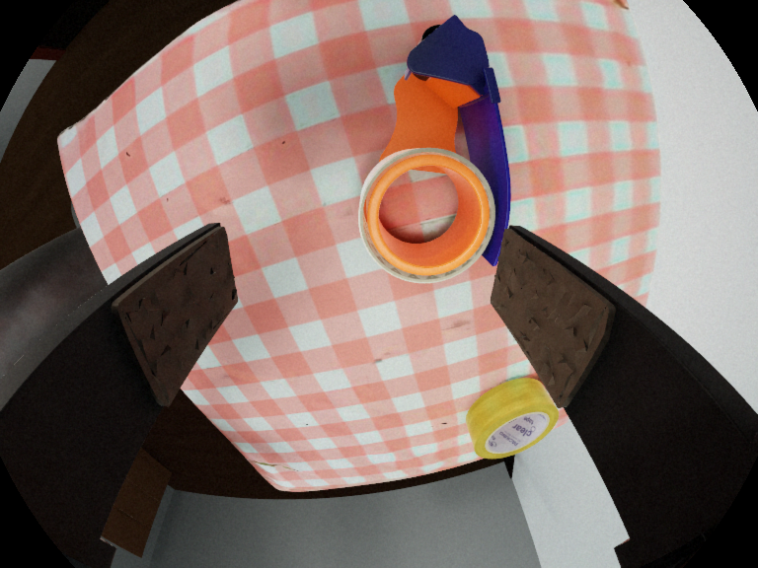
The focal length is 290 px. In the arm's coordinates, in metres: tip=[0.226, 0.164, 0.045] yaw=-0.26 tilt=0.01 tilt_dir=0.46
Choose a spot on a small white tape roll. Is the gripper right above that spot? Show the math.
Small white tape roll: pixel (374, 176)
Spot straight below the gripper: (365, 195)
Gap right in the image ≈ 0.005 m
Gap up in the image ≈ 0.017 m
Image right, in the arm's axes = (cos(yaw), sin(yaw)) = (cos(-0.26), sin(-0.26)) = (0.966, -0.257)
Image up, in the arm's axes = (-sin(yaw), cos(yaw)) = (0.257, 0.966)
Move = gap right · image right + gap up · image up = 0.005 · (0.966, -0.257) + 0.017 · (0.257, 0.966) = (0.009, 0.015) m
Goal = tip + move = (0.226, 0.164) + (0.009, 0.015) = (0.235, 0.179) m
Distance to move = √(0.009² + 0.015²) = 0.017 m
Lined up (within 0.02 m)? 0.017 < 0.02, so yes
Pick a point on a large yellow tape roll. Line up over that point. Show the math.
Large yellow tape roll: pixel (509, 437)
Spot straight below the gripper: (365, 195)
Gap right in the image ≈ 0.187 m
Gap up in the image ≈ -0.281 m
Image right, in the arm's axes = (cos(yaw), sin(yaw)) = (cos(-0.26), sin(-0.26)) = (0.966, -0.257)
Image up, in the arm's axes = (-sin(yaw), cos(yaw)) = (0.257, 0.966)
Move = gap right · image right + gap up · image up = 0.187 · (0.966, -0.257) + (-0.281) · (0.257, 0.966) = (0.108, -0.320) m
Goal = tip + move = (0.226, 0.164) + (0.108, -0.320) = (0.334, -0.156) m
Distance to move = √(0.108² + (-0.320)²) = 0.338 m
Lined up before moving (within 0.02 m)? 0.338 ≥ 0.02, so no
